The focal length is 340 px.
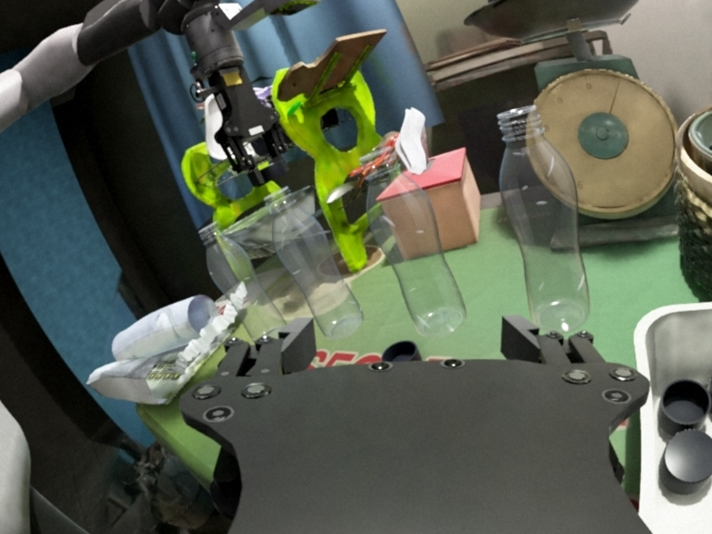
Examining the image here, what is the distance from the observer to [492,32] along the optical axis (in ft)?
1.32

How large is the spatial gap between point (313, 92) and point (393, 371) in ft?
1.94

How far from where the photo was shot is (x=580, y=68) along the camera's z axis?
1.235ft

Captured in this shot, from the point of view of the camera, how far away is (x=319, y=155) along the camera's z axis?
585 millimetres

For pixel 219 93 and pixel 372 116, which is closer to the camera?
pixel 219 93

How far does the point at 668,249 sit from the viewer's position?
0.962 ft

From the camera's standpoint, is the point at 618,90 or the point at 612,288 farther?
the point at 618,90

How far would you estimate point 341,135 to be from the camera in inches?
34.38

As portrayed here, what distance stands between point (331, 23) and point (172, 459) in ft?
5.84

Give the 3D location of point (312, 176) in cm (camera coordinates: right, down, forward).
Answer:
(-16.3, -33.1, 122.1)

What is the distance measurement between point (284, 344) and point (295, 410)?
0.05m

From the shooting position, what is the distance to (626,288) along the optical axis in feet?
0.93

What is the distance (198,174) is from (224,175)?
0.928 feet

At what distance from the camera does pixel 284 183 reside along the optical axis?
1.31 m

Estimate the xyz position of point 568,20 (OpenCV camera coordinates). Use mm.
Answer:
(260, -326, 300)

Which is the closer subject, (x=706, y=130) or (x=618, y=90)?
(x=706, y=130)

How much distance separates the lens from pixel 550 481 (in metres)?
0.03

